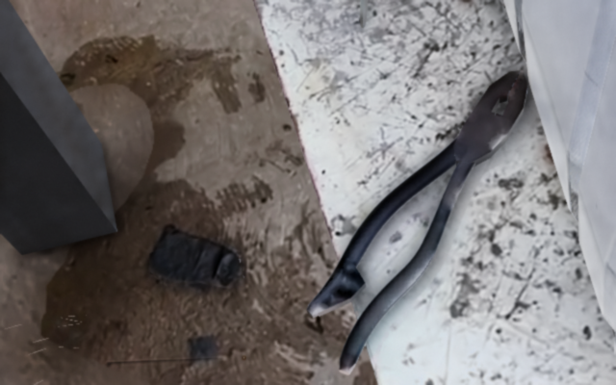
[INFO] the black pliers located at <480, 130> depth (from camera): 929mm
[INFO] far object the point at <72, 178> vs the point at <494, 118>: The point at <72, 178>
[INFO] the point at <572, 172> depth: 764mm
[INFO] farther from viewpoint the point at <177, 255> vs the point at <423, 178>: The point at <177, 255>
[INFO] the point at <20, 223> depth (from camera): 1688mm
